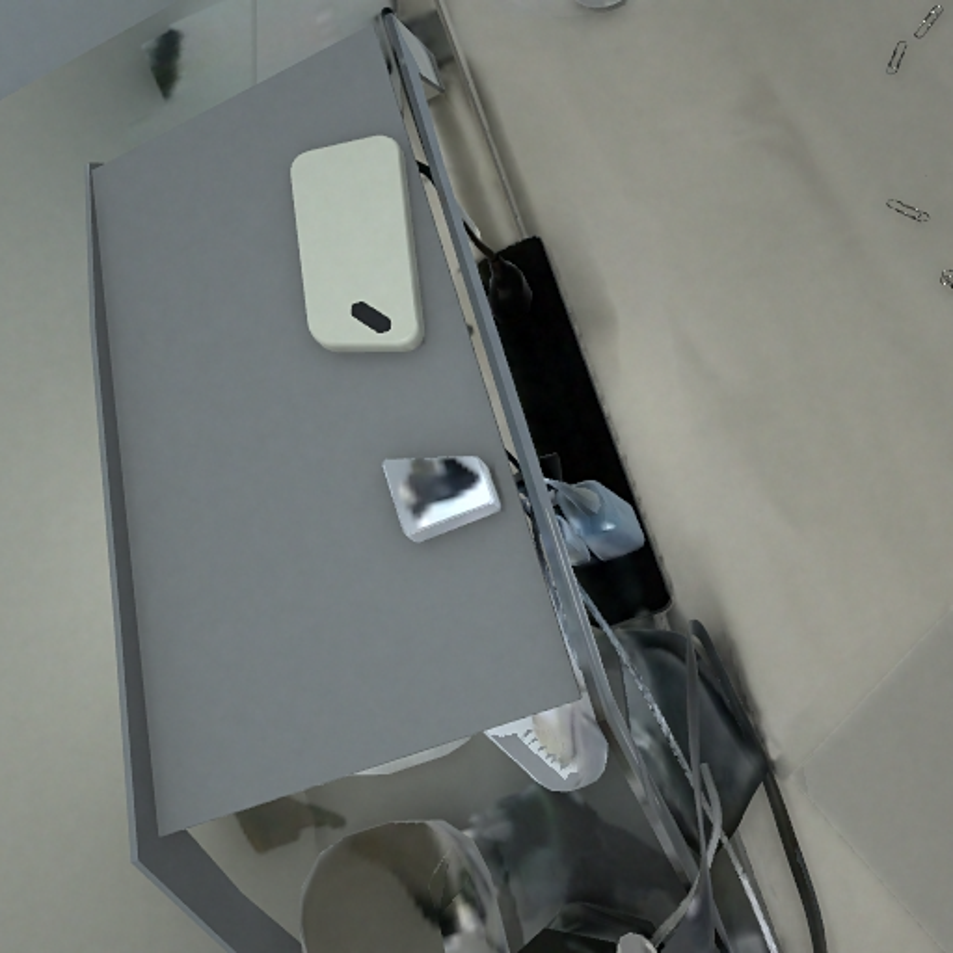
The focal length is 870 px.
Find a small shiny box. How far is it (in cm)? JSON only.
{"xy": [425, 486], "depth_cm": 41.3}
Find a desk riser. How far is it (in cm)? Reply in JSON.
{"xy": [255, 419], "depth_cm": 48.0}
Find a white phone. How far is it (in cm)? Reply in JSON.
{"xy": [348, 196], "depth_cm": 49.5}
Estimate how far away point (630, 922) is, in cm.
47.1
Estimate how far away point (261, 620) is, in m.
0.438
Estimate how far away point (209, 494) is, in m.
0.474
